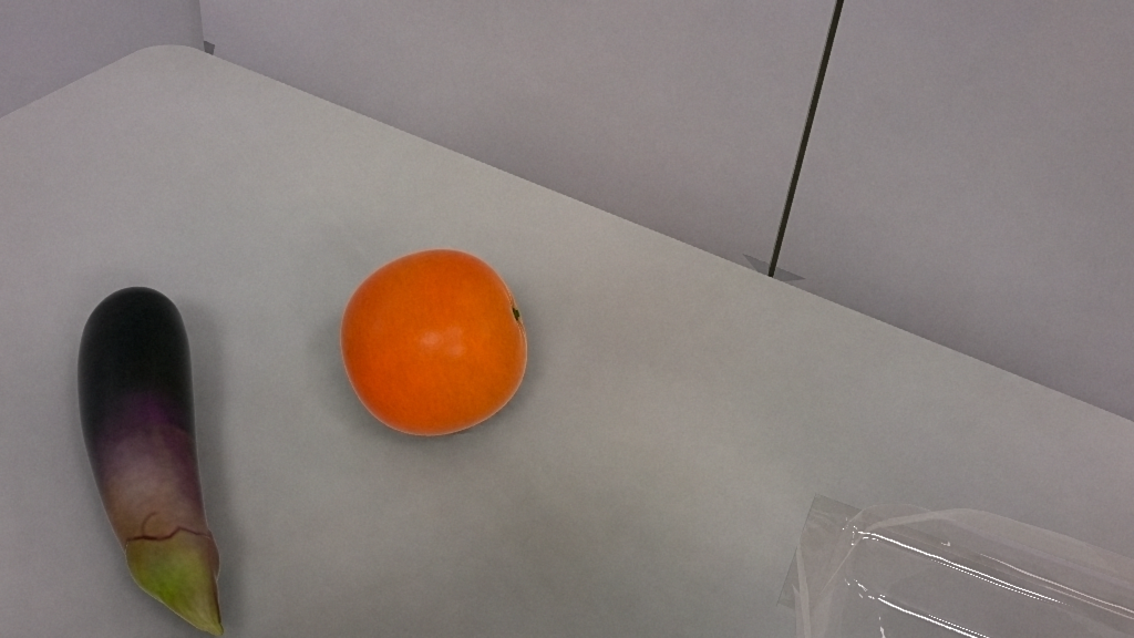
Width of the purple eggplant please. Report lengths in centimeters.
It measures about 3.9 centimetres.
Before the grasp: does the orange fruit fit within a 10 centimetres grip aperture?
Yes
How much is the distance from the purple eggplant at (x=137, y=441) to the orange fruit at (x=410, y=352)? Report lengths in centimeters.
It's about 10.7 centimetres.
